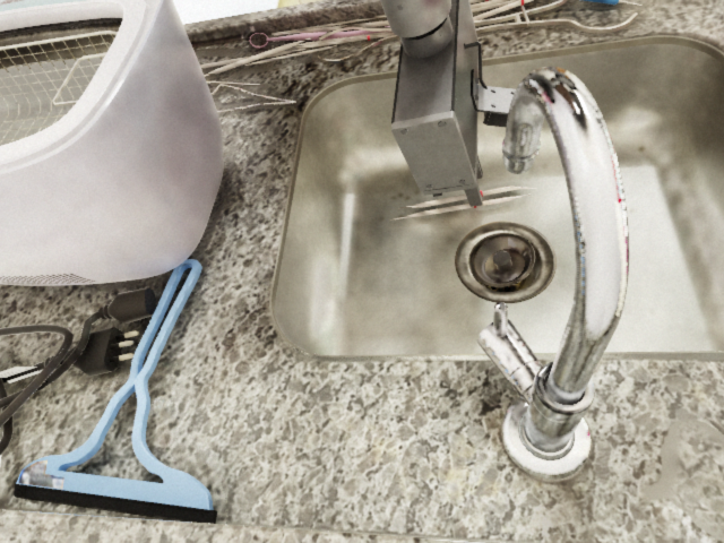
Where along the depth axis is the spot at column 55, row 131, counting from the camera in centimeters? Just the number.
26.8
The spot at column 524, row 350 is how far from the camera in centimeters? Just the number.
26.1
Please give distance of the black appliance plug @ column 140, row 301 from the chrome tap spout @ column 580, row 153. I need it in centimeters. Just the number.
32.7
Compute the depth of the chrome tap spout @ column 580, row 153 in camera coordinates. I need it in centimeters. Just the number.
15.1
Are the camera and the spot at column 463, row 51 separated by more than 20 cm? Answer yes or no.
Yes
Looking at this photo, is the blue squeegee @ column 180, row 489 or the metal sink strainer @ column 494, row 266 farther from where the picture was taken?
metal sink strainer
